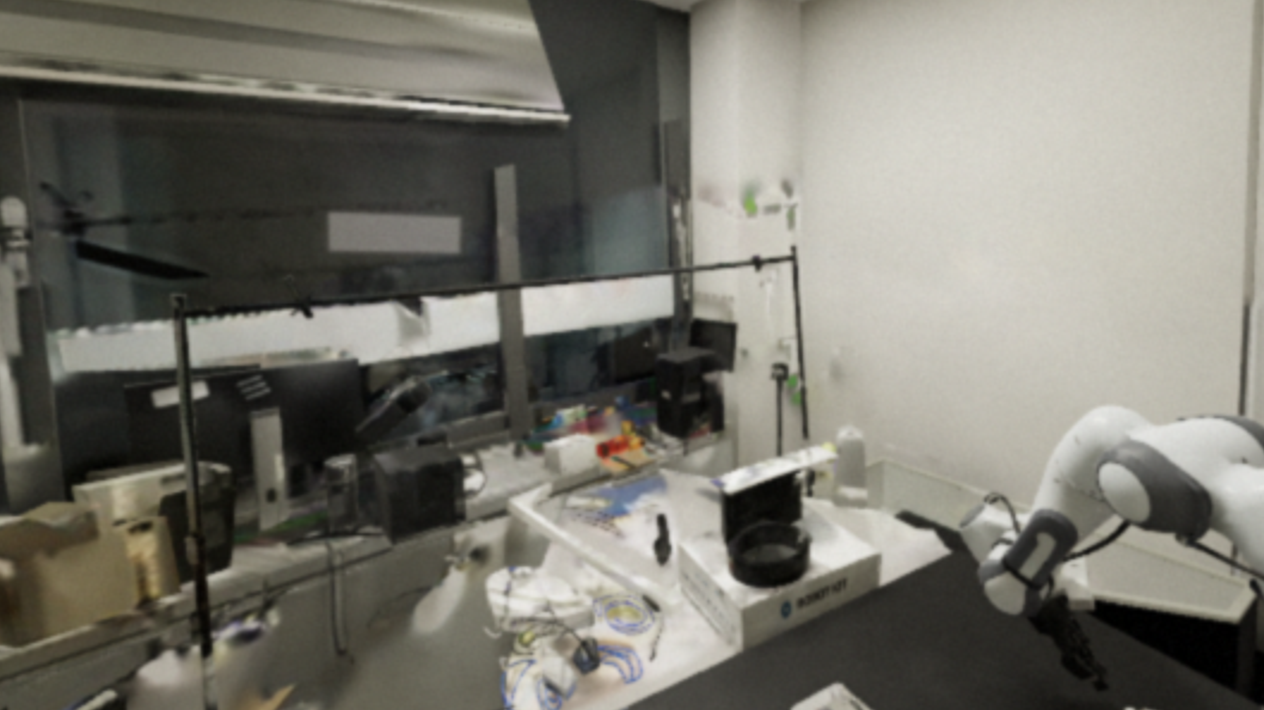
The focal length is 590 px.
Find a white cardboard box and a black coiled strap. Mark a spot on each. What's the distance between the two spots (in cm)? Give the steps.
White cardboard box: pixel (851, 572), depth: about 146.7 cm
Black coiled strap: pixel (770, 555), depth: about 147.7 cm
Offset in the image plane: about 20.3 cm
Depth offset = 147.7 - 146.7 = 1.0 cm
Straight-line distance = sqrt(offset in the image plane^2 + depth offset^2) = sqrt(20.3^2 + 1.0^2) = 20.3 cm
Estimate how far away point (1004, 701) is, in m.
1.14
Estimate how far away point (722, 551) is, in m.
1.53
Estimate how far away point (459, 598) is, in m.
1.93
